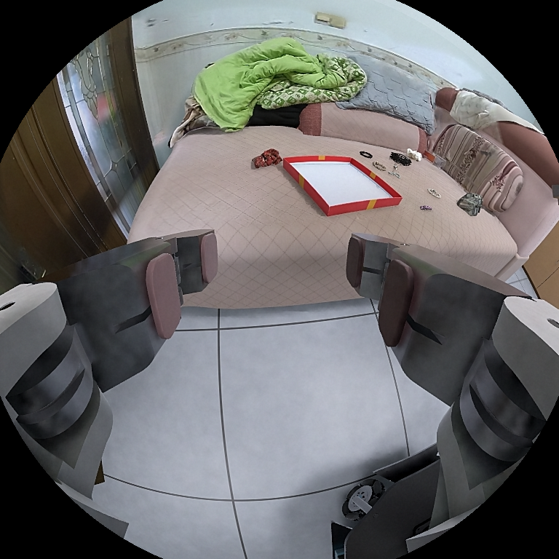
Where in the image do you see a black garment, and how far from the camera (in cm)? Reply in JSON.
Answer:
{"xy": [273, 119], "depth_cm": 81.5}

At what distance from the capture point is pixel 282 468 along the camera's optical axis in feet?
1.455

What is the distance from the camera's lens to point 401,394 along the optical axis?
579mm

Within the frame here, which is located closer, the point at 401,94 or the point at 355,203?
the point at 355,203

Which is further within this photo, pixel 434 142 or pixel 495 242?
pixel 434 142

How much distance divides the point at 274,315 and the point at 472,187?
4.025 feet

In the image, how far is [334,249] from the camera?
17.39 inches

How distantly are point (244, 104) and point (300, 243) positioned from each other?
2.489 feet

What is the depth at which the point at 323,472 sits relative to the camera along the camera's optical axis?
1.424 ft

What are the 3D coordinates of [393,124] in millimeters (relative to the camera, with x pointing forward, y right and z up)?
(828, 646, 877)

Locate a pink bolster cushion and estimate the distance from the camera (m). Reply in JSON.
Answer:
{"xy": [362, 132], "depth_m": 0.841}

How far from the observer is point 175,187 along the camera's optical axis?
497 mm

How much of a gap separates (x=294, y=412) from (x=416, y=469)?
43.6 centimetres

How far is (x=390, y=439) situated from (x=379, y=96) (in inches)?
59.51

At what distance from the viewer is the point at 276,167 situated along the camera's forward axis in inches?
23.04

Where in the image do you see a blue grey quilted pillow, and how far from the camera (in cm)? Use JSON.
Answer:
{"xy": [407, 94], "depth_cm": 65.7}

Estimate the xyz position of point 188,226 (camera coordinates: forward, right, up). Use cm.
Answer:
(41.3, -19.8, 11.4)

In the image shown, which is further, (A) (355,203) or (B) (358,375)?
(B) (358,375)

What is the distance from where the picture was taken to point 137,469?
0.367 meters

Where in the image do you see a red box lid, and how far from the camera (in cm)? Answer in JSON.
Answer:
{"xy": [323, 183], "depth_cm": 53.5}

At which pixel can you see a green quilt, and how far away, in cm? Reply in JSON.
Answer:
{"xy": [231, 108], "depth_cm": 67.1}

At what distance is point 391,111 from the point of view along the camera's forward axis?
761 mm

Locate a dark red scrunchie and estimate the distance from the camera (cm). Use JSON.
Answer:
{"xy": [269, 154], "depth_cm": 56.9}
